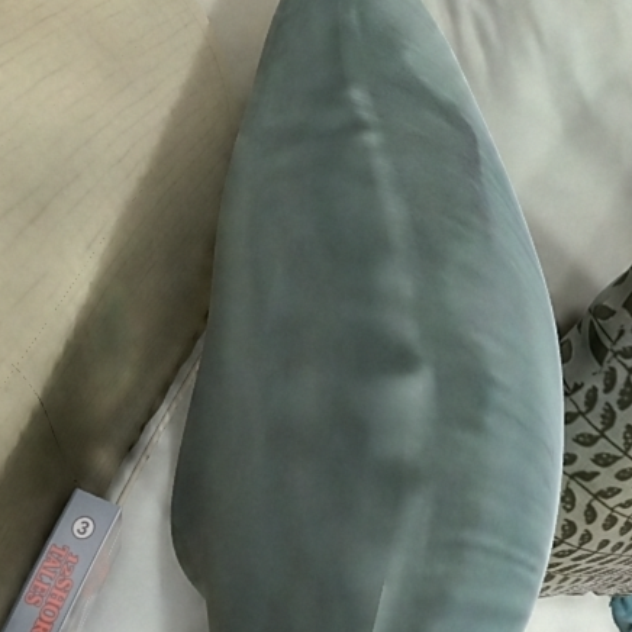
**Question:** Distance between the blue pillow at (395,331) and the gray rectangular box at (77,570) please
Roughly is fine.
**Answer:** About 19 cm apart.

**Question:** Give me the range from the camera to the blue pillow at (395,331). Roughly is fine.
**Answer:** The camera is 12 cm from the blue pillow at (395,331).

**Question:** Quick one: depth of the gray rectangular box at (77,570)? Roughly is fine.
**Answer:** Close to 21 cm.

